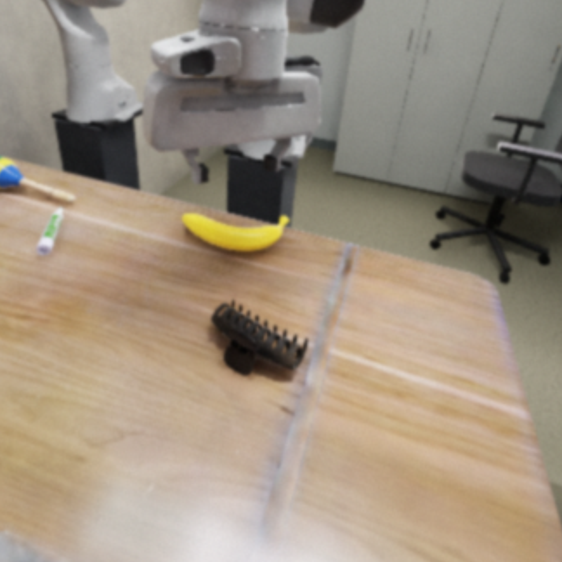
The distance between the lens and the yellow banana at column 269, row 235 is 587 millimetres.
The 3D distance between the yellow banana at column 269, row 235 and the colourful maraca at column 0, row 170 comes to 479 millimetres.
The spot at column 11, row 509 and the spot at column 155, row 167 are 2111 millimetres apart.
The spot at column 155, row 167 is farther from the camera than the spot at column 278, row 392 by 1765 millimetres.
